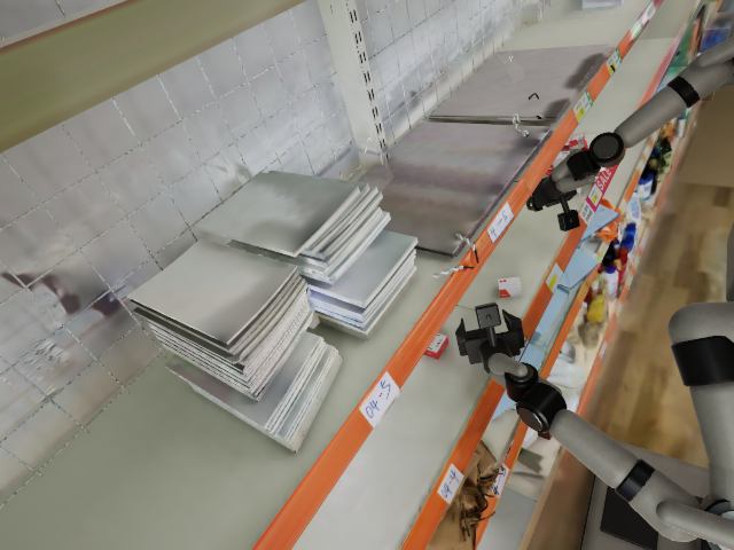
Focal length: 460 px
camera to the notebook at column 266, row 203 distance pls
Say it as you would aloud.
Six hundred thirty-seven millimetres.
the depth at the point at column 29, row 120? Say it as you would aloud.
Two hundred seven millimetres.
Please report the distance between the lens and the point at column 549, row 312. Say it as you would aloud.
One thousand four hundred nineteen millimetres.
Give the depth of the point at column 171, row 345 relative to the camera. Say it as you would aloud.
Five hundred sixty-seven millimetres.
Which is closer to where the photo was taken from, the point at column 332, row 397 or the point at column 248, row 504?
The point at column 248, row 504.
Which is further into the scene, the point at column 274, row 194 or the point at column 284, row 447?
The point at column 274, row 194.
